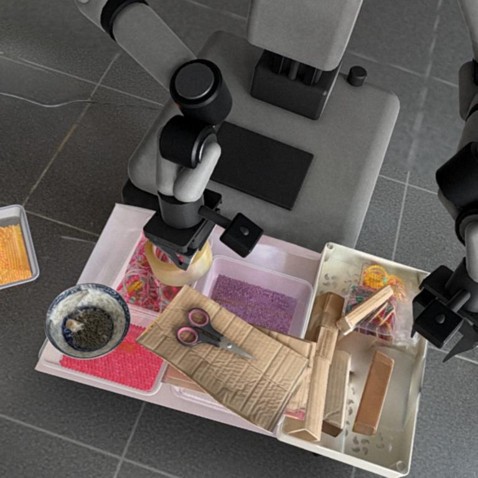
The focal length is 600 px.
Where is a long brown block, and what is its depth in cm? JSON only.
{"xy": [374, 398], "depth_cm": 91.3}
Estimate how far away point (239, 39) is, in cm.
137.0
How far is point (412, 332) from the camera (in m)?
0.819
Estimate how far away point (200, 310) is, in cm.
86.5
